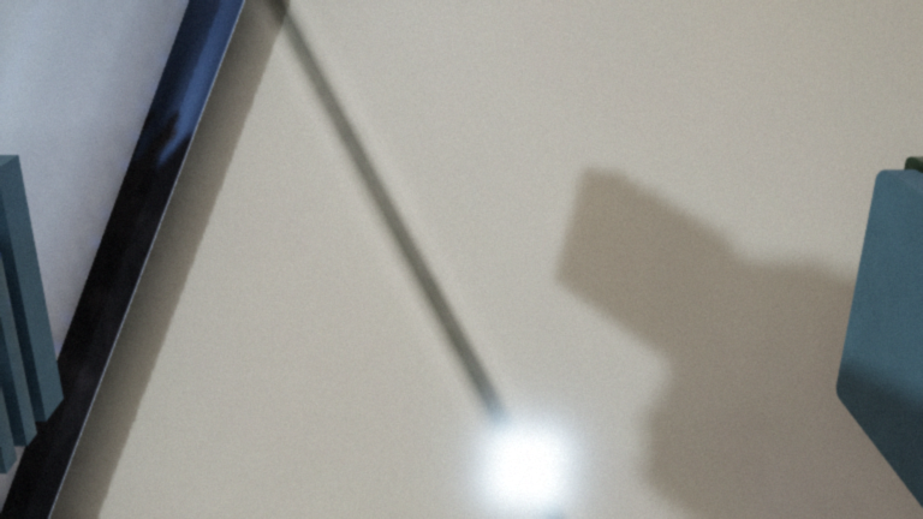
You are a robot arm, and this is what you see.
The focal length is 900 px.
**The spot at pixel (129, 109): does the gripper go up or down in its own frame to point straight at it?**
down

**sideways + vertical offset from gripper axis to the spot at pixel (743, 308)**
5.8 centimeters right, 4.3 centimeters down

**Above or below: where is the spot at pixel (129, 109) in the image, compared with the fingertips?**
above

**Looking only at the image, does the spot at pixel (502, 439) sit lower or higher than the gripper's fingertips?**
lower

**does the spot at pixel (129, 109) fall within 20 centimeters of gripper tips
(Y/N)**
Y

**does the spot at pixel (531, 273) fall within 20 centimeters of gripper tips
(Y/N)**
Y

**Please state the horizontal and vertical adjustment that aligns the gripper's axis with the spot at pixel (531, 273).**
1.8 centimeters right, 4.3 centimeters down

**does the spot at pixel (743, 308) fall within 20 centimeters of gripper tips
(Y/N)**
Y

